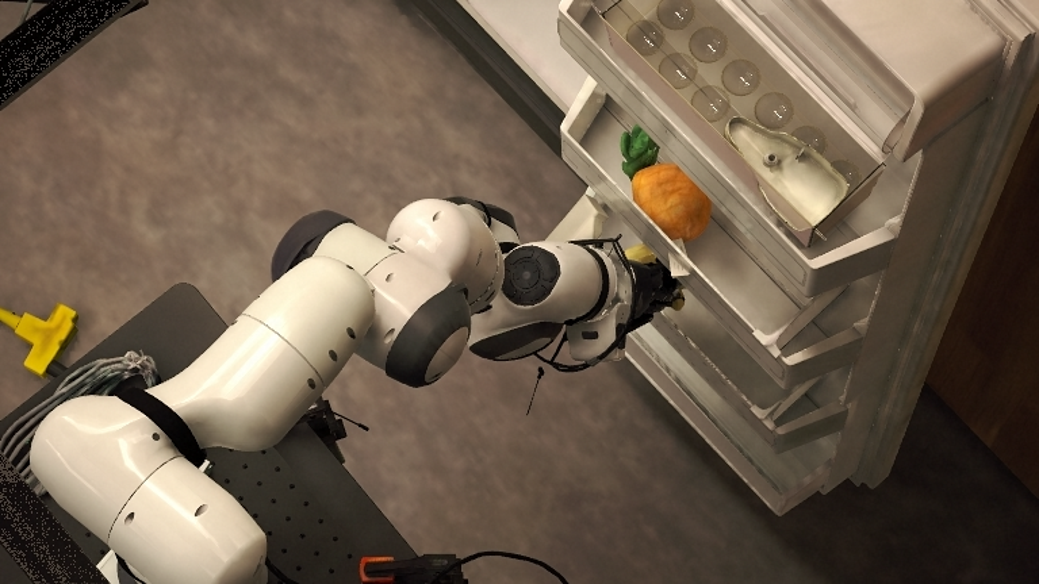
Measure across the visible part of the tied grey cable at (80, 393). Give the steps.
Physical size ≈ 17.7 cm
Opposite edges: (9, 427), (154, 360)
Apparent size = sqrt((154 - 9)^2 + (427 - 360)^2) = 160 px
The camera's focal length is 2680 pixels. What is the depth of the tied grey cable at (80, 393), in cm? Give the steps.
Depth = focal length * physical size / apparent size = 2680 * 17.7 / 160 = 296.5 cm
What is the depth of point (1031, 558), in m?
3.856
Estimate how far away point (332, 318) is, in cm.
256.8
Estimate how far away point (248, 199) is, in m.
4.069
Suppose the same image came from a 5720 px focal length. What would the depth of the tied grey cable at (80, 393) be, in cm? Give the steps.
Depth = focal length * physical size / apparent size = 5720 * 17.7 / 160 = 632.8 cm
